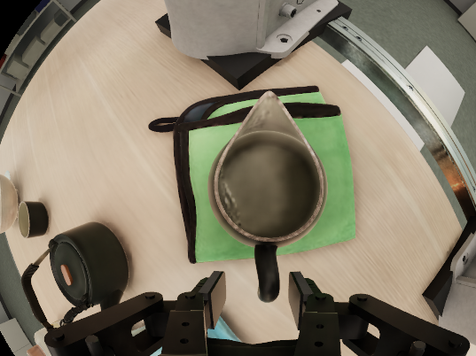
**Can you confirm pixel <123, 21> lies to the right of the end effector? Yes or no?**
no

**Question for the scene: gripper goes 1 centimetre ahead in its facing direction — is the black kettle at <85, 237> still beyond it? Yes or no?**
yes

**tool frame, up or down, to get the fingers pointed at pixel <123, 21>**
up

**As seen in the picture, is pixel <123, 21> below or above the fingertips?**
above

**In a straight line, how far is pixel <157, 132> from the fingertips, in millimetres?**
183 millimetres

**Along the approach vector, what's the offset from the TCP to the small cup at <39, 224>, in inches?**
1.9 inches

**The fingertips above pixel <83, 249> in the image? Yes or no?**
no

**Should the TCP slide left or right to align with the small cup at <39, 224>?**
left

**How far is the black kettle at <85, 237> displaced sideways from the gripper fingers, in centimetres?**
16.7 centimetres left

